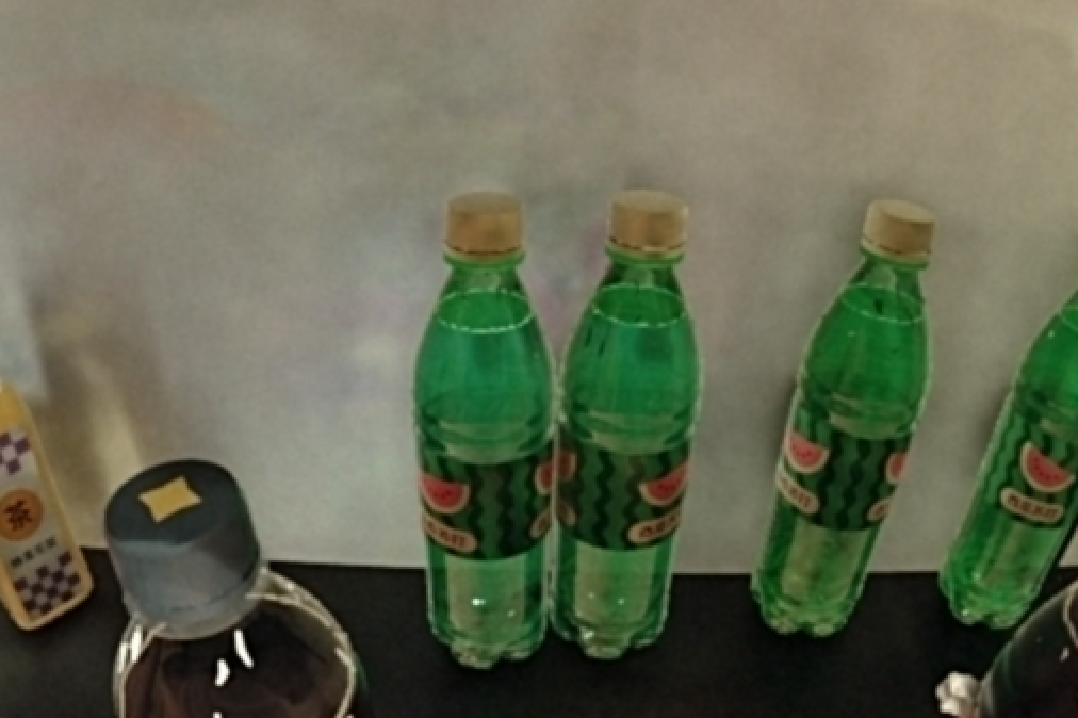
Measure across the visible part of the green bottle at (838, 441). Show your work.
Real span ≈ 6.0 cm
Endpoints: (786, 428), (907, 459)
Span in pixels = √((907 − 786)² + (459 − 428)²) = 125 px
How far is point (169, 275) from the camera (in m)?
0.35
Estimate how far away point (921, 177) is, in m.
0.35
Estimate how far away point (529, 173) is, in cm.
34.4
